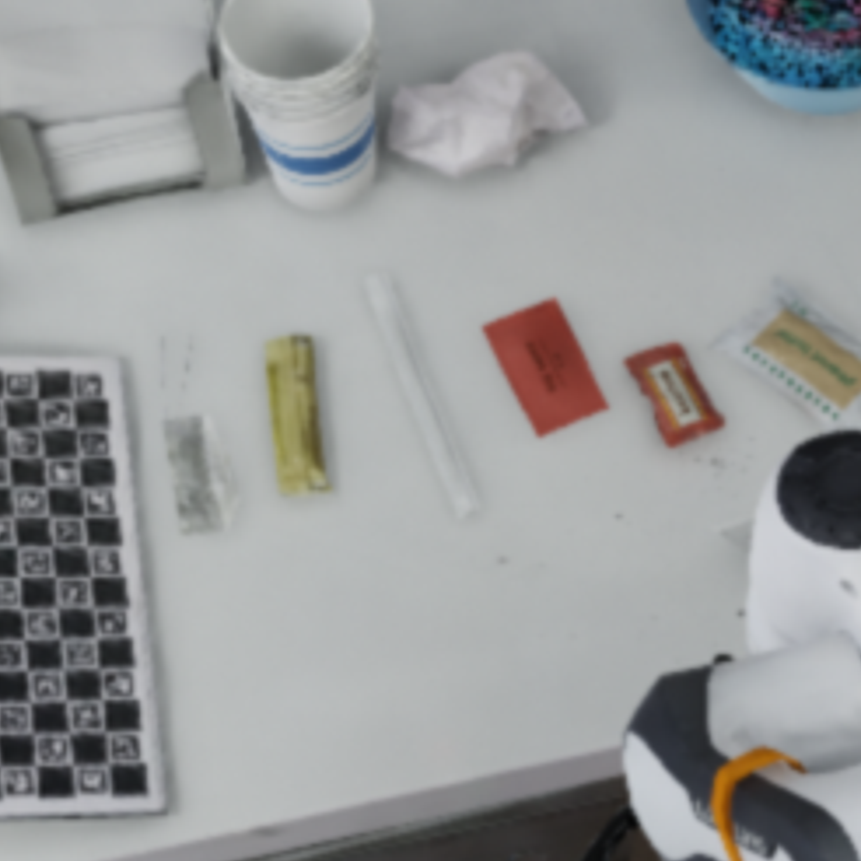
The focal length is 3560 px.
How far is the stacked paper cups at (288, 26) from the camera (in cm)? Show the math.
Physical size ≈ 9.1 cm
Endpoints: (217, 26), (374, 26)
Size in the image = 374 - 217 = 157 px
Distance = focal length * physical size / size in the image = 3560 * 9.1 / 157 = 206.3 cm
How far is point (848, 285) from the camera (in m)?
2.15
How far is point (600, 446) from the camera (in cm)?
209.4
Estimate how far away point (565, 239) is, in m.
2.16
